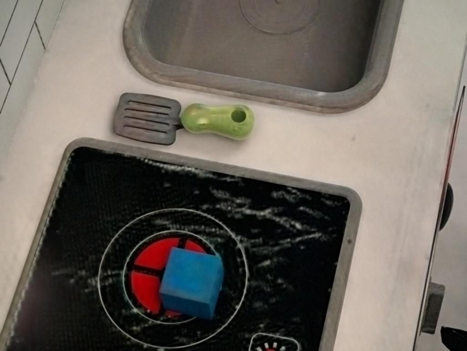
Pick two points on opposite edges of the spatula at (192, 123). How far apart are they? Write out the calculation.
Physical size ~ 9.2 cm
Edge pixels: (115, 115), (253, 130)
Size in the image = sqrt((253 - 115)**2 + (130 - 115)**2) = 139 px
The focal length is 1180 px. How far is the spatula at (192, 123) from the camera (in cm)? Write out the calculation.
Distance from the camera = focal length * physical size / size in the image = 1180 * 9.2 / 139 = 78.1 cm
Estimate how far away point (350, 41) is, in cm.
86.6
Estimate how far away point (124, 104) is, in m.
0.77
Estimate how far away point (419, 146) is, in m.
0.75
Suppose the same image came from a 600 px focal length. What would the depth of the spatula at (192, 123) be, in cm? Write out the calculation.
Distance from the camera = focal length * physical size / size in the image = 600 * 9.2 / 139 = 39.7 cm
